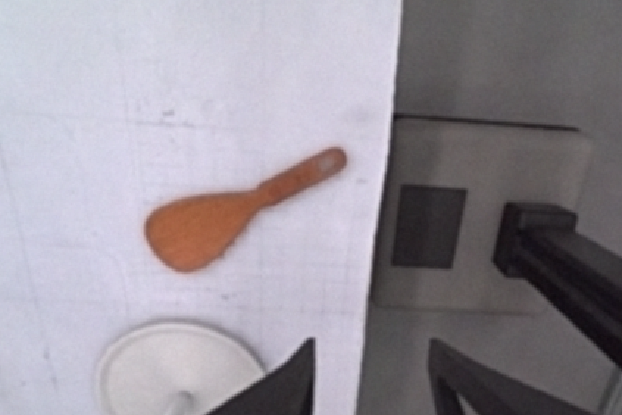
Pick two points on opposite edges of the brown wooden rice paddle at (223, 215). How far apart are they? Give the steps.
Real size: about 22.2 cm
Opposite edges: (152, 251), (345, 155)
Size in pixels = sqrt((345 - 152)^2 + (251 - 155)^2) = 216 px
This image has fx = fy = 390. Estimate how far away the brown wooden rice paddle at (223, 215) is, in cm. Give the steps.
Depth = focal length * real size / size in pixels = 390 * 22.2 / 216 = 40.1 cm
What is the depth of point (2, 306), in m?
0.432
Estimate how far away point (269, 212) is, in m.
0.399
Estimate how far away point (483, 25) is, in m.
0.924
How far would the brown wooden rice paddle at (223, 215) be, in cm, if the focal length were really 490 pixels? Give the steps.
Depth = focal length * real size / size in pixels = 490 * 22.2 / 216 = 50.4 cm
